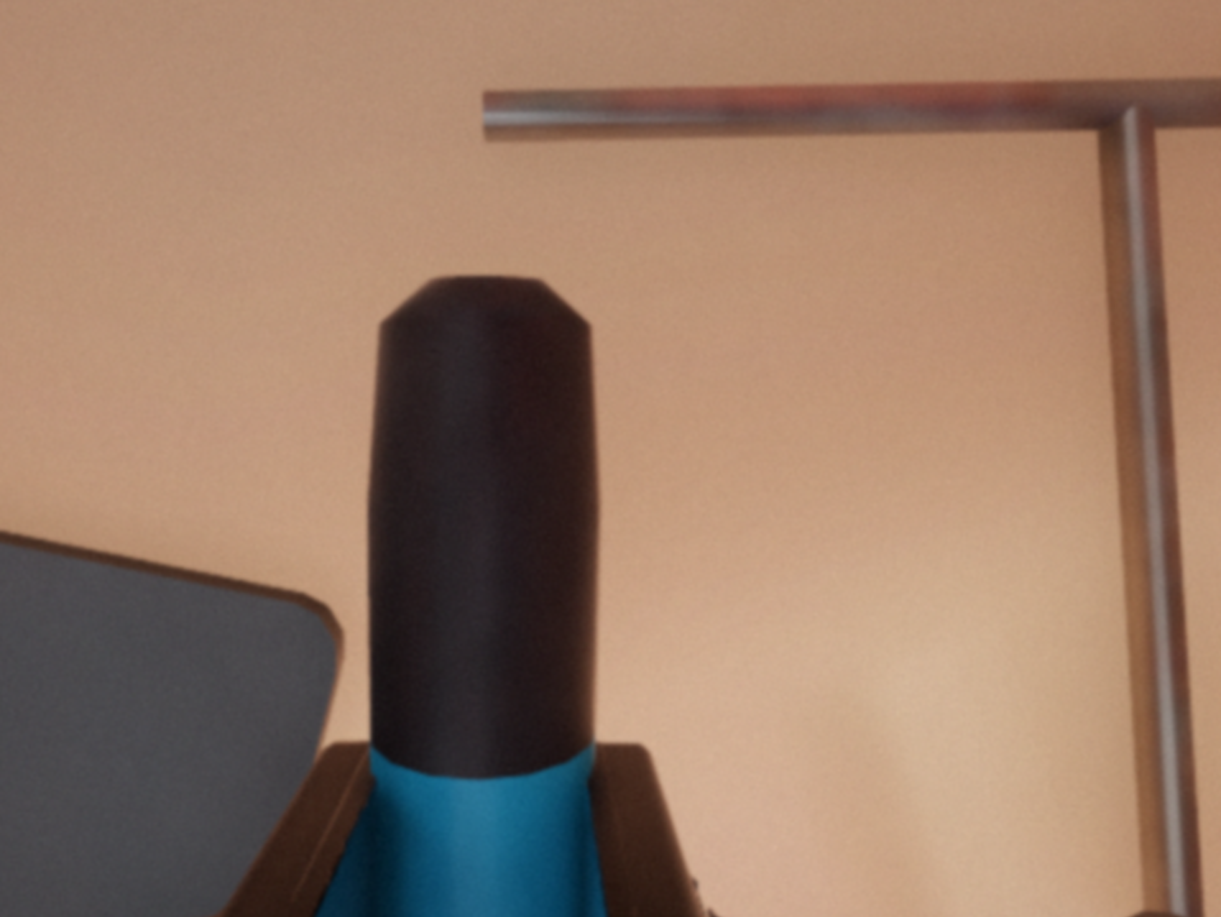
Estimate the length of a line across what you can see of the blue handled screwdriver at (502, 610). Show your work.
Real size ~ 2.0 cm
Opposite edges: (367, 610), (600, 610)
Size in pixels = 600 - 367 = 233 px
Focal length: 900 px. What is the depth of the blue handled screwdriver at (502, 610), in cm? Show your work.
Depth = focal length * real size / size in pixels = 900 * 2.0 / 233 = 7.7 cm
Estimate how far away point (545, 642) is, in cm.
7.2
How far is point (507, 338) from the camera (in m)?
0.072
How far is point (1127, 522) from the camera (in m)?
0.122
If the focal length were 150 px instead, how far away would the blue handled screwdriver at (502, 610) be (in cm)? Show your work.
Depth = focal length * real size / size in pixels = 150 * 2.0 / 233 = 1.3 cm
